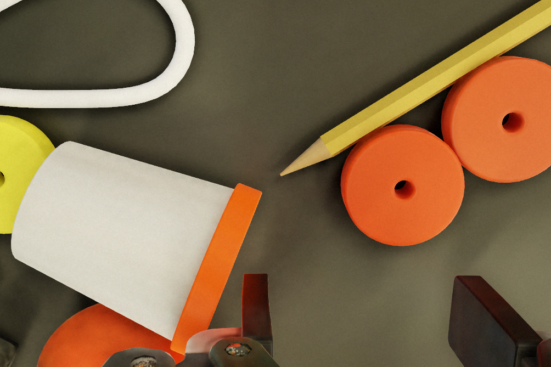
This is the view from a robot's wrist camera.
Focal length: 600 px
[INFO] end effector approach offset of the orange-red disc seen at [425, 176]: 1.1 centimeters
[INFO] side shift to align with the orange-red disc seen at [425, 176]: 2.0 centimeters to the right
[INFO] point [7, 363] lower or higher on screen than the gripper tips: Lower
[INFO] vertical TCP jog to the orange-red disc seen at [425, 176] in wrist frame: 3.3 centimeters up
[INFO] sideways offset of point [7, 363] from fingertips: 10.7 centimeters to the left
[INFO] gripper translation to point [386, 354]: 1.5 centimeters to the right / 3.1 centimeters down / 2.3 centimeters forward
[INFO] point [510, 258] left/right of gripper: Right
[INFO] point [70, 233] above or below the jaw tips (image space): Above
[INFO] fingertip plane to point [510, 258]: 2.1 centimeters
